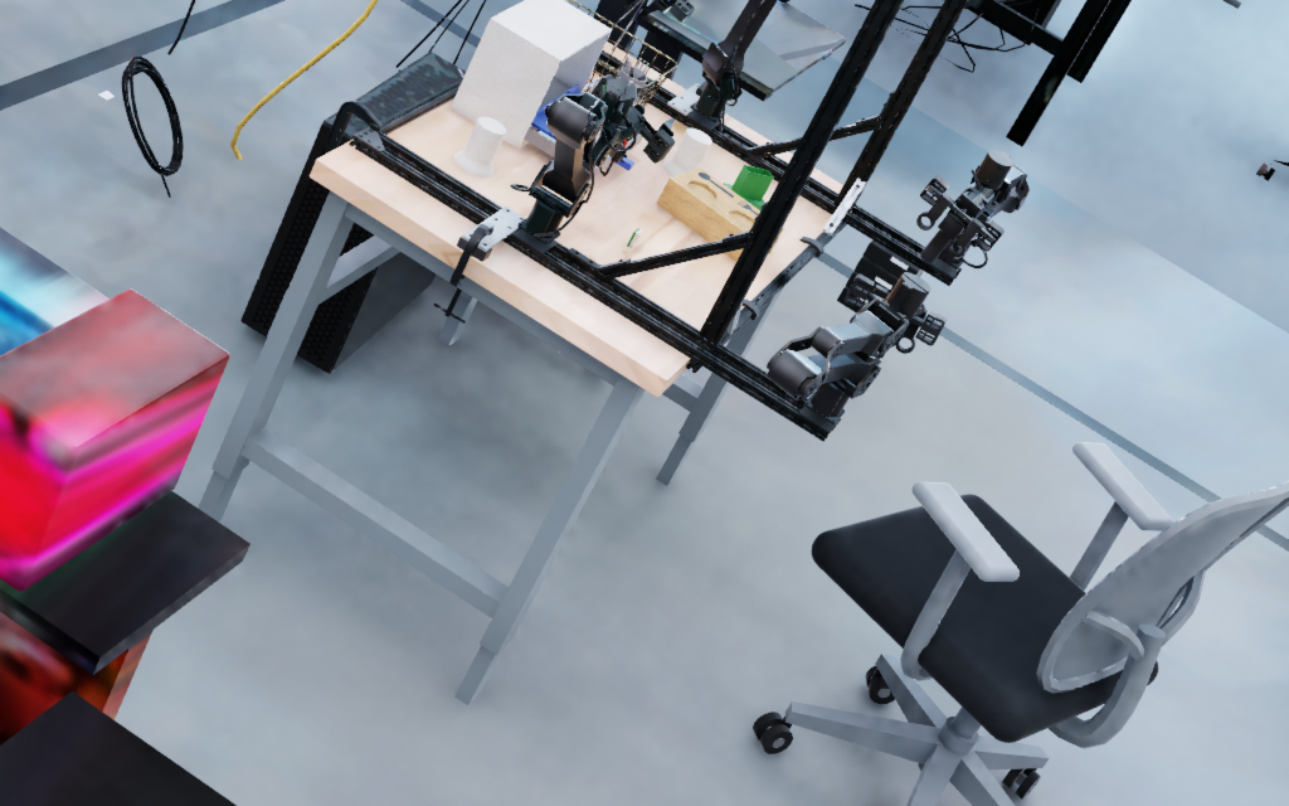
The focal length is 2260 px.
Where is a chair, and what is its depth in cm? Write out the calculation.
Location: (1010, 624)
Opposite edges: (811, 549), (1158, 662)
Size in pixels = sqrt((1158 - 811)**2 + (662 - 549)**2) = 365 px
Real size ~ 69.1 cm
Distance = focal length * real size / size in pixels = 2260 * 69.1 / 365 = 427.9 cm
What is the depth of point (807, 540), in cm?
537.3
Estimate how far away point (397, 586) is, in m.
4.544
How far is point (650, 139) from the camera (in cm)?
415.0
